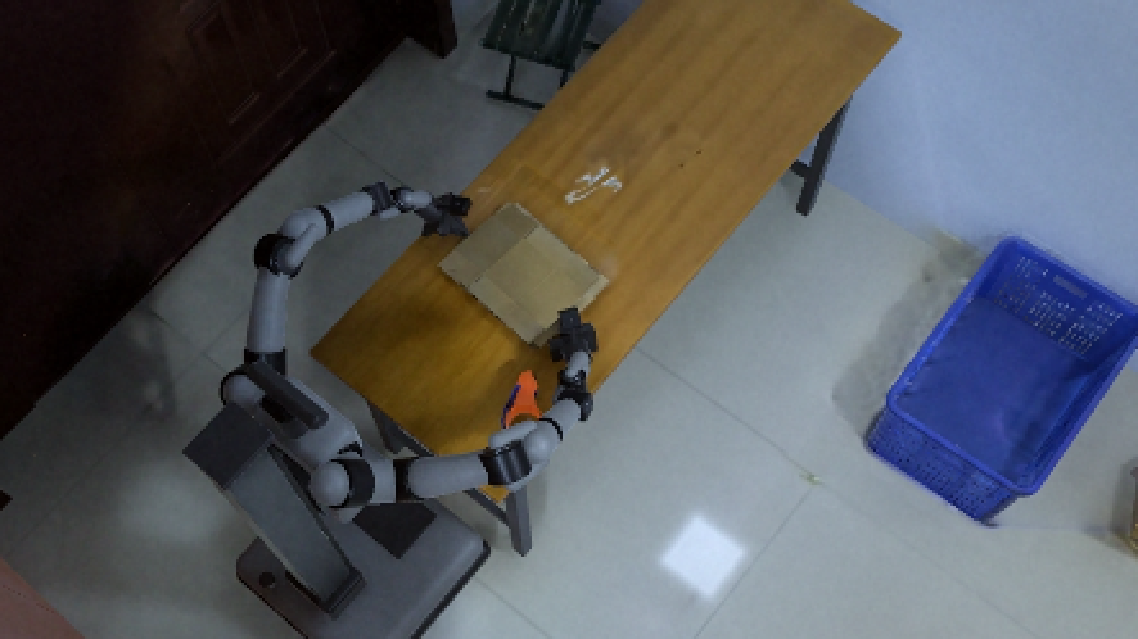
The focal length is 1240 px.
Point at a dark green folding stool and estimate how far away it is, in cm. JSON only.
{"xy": [558, 29], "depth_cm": 366.3}
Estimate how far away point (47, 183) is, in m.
3.08
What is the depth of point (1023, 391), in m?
3.40
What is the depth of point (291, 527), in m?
2.53
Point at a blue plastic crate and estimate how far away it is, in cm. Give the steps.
Position in the image: (1005, 411)
Edge pixels: (929, 490), (1080, 272)
Size in the image = √((1080 - 929)² + (490 - 272)²) = 265 px
Physical size ≈ 67.9 cm
Depth = focal length · physical size / size in the image = 1240 · 67.9 / 265 = 317.7 cm
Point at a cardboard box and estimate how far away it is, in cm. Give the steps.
Position in the image: (520, 275)
Edge pixels: (487, 307), (552, 234)
Size in the image = √((552 - 487)² + (307 - 234)²) = 98 px
Physical size ≈ 23.0 cm
Depth = focal length · physical size / size in the image = 1240 · 23.0 / 98 = 291.0 cm
